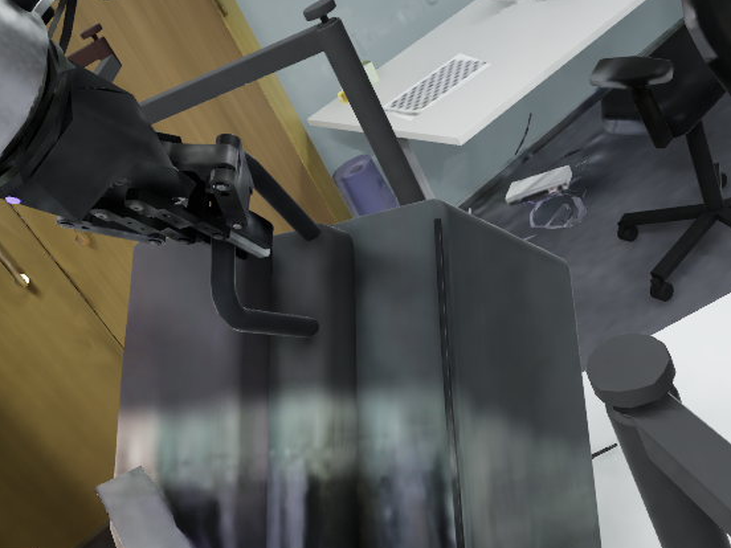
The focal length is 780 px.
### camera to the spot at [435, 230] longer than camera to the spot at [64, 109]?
Yes

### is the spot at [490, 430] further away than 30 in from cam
No

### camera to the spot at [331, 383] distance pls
Approx. 20.0 in

